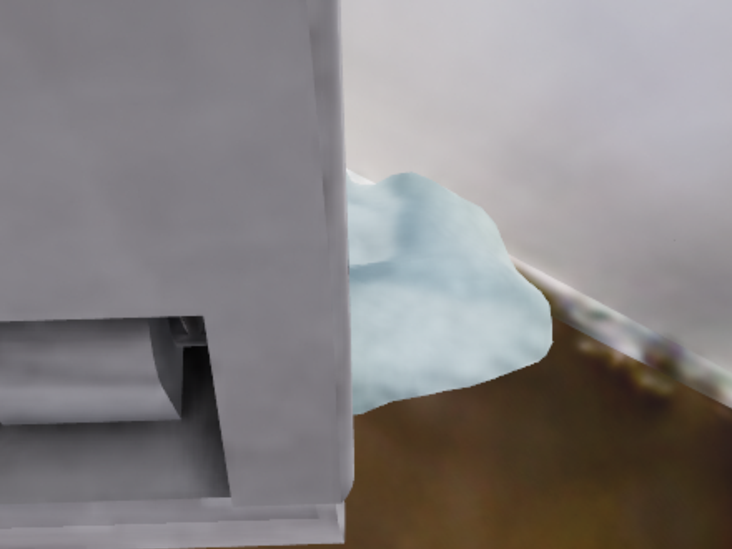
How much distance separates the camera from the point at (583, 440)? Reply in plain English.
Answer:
The point at (583, 440) sits about 78 centimetres away.
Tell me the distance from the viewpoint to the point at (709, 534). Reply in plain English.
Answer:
I'd say 82 centimetres.
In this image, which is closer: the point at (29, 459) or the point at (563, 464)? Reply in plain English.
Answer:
Closer: the point at (29, 459)
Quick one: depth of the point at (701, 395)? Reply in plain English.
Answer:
Its depth is about 87 centimetres.
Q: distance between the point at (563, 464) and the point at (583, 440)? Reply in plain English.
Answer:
The distance is about 3 centimetres.
